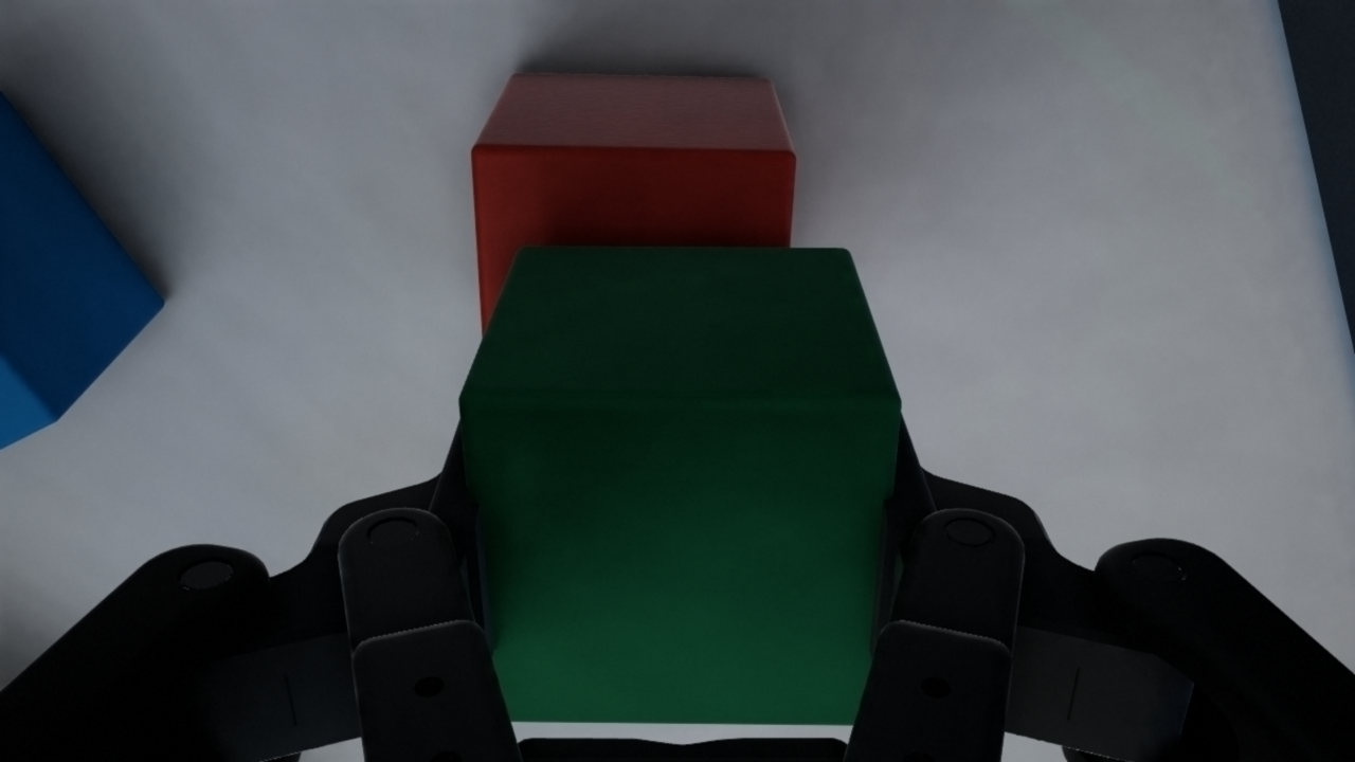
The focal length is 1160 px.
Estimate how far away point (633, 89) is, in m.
0.21
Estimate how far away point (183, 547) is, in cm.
12.4
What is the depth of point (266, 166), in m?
0.23
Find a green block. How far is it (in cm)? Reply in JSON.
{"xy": [741, 382], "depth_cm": 13.2}
